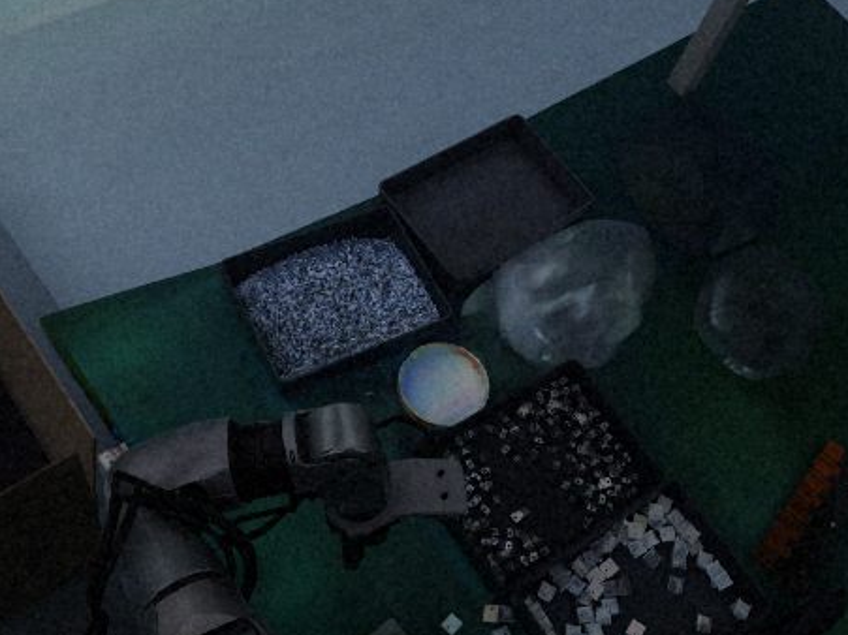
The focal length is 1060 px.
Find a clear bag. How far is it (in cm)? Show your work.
Location: (600, 278)
Edge pixels: (532, 246), (593, 368)
Size in the image = sqrt((593 - 532)^2 + (368 - 246)^2) = 136 px
Actual size ≈ 16.3 cm
Distance from the camera = focal length * actual size / size in the image = 1060 * 16.3 / 136 = 127.0 cm
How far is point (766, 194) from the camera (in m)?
1.358
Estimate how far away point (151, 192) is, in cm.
201.8
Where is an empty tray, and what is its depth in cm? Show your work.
Location: (508, 211)
Edge pixels: (453, 144), (518, 253)
Size in the image = sqrt((518 - 453)^2 + (253 - 144)^2) = 127 px
Actual size ≈ 15.5 cm
Distance from the camera = focal length * actual size / size in the image = 1060 * 15.5 / 127 = 129.4 cm
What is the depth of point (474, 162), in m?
1.287
